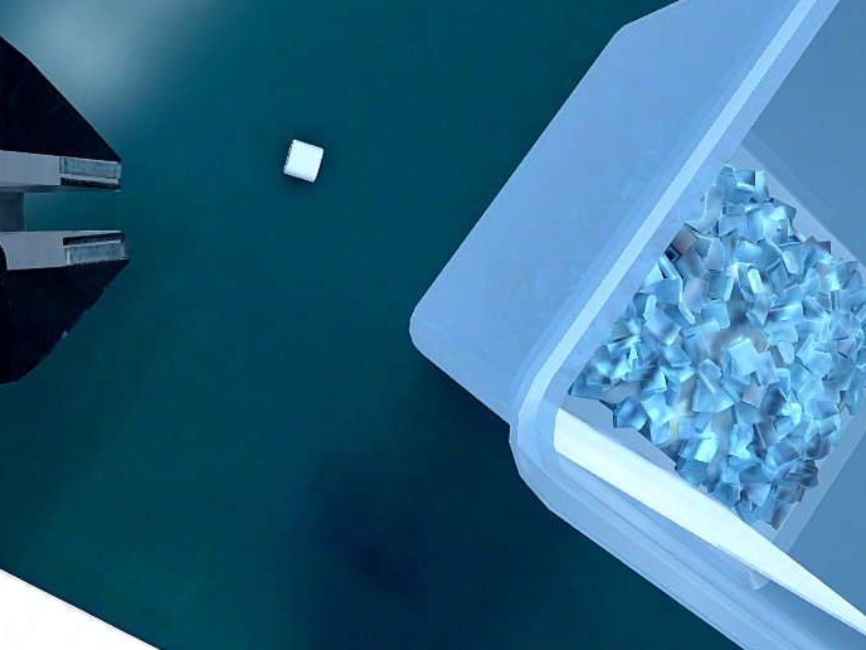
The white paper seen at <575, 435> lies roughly 14.0 cm from the fingertips.
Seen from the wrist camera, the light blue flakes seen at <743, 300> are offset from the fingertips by 16.2 cm to the right.
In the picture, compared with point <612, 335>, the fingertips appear higher.
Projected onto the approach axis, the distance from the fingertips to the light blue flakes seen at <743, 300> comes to 14.8 cm.
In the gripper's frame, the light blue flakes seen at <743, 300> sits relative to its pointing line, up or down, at 3.0 cm down.
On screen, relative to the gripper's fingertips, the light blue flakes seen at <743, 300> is lower.
